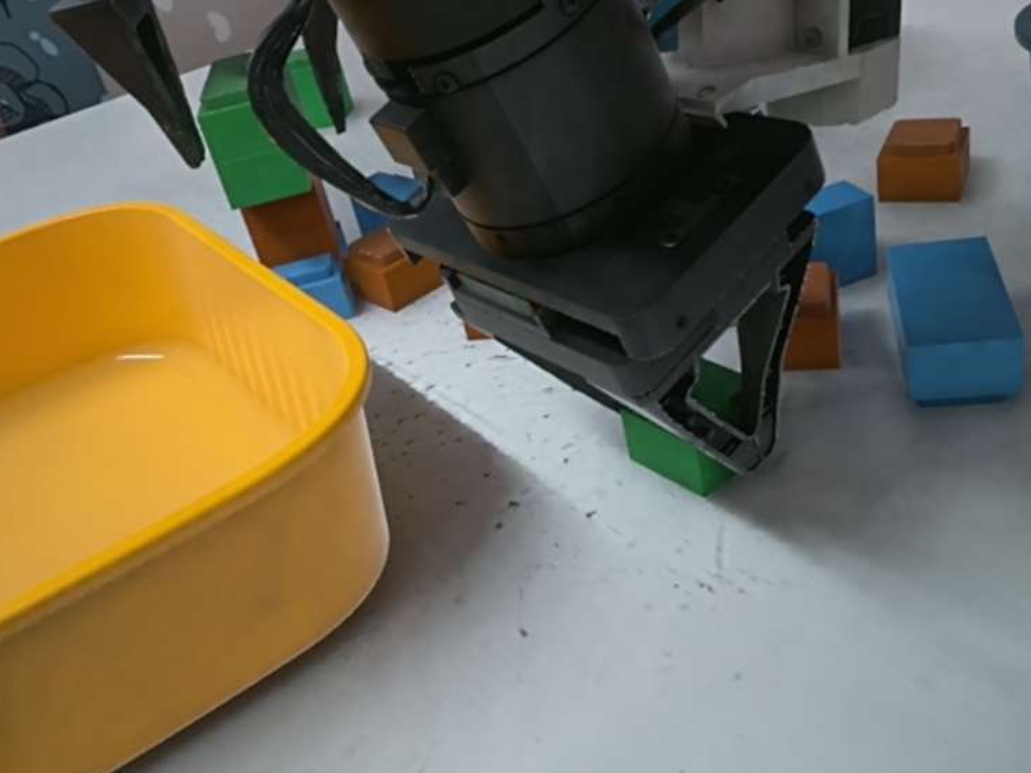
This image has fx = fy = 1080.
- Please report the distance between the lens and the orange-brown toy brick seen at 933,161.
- 16.7 inches.
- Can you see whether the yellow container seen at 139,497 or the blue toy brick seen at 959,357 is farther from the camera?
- The yellow container.
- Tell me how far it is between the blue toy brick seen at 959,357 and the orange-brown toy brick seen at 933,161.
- 5.6 inches.
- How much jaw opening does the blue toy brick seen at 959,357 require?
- 1.4 inches.
